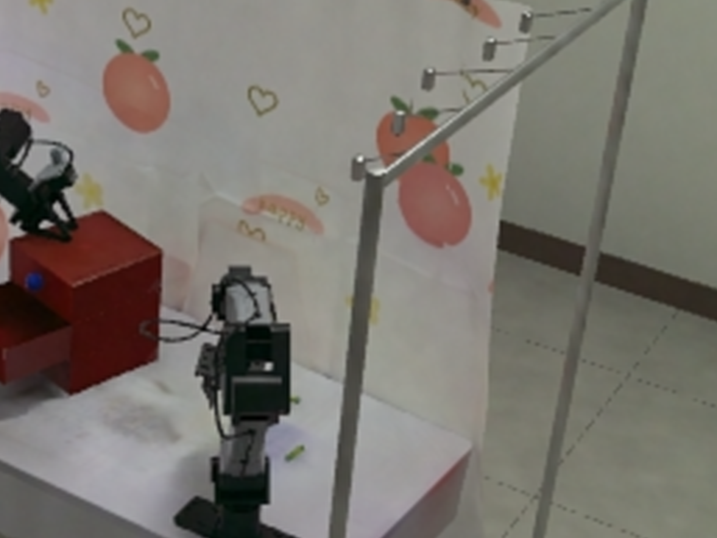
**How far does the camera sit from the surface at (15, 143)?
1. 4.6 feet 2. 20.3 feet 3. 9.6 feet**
3. 9.6 feet

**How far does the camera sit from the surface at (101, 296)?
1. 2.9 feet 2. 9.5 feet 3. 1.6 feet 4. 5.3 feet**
2. 9.5 feet

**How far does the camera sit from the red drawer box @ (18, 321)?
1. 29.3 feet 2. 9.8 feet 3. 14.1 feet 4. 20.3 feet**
2. 9.8 feet

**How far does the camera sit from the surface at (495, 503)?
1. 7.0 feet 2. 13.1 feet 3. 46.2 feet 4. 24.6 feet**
2. 13.1 feet

